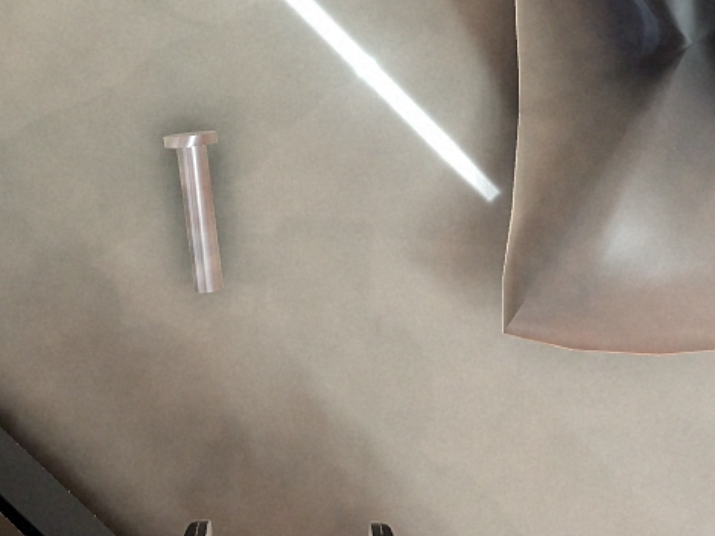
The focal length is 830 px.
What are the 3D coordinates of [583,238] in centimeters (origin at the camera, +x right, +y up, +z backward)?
(2.9, 0.4, -10.9)

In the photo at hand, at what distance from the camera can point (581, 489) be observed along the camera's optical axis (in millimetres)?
172

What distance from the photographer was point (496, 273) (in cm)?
16.4

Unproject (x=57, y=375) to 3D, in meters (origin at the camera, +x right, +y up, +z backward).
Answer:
(-0.060, -0.021, -0.163)

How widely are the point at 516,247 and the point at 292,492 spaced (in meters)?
0.079

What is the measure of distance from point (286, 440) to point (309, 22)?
0.082 meters

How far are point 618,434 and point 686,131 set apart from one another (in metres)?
0.081

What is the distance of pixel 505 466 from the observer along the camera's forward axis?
0.560 ft

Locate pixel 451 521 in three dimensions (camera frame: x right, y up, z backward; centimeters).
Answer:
(1.8, -5.0, -17.2)

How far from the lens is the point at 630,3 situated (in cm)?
10.8

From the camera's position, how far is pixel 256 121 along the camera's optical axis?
6.15 inches

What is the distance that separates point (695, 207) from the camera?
0.352 feet

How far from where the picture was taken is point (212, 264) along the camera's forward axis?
0.155 m

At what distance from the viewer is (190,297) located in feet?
0.530

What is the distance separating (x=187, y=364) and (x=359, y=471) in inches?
1.59

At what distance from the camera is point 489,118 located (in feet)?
0.520
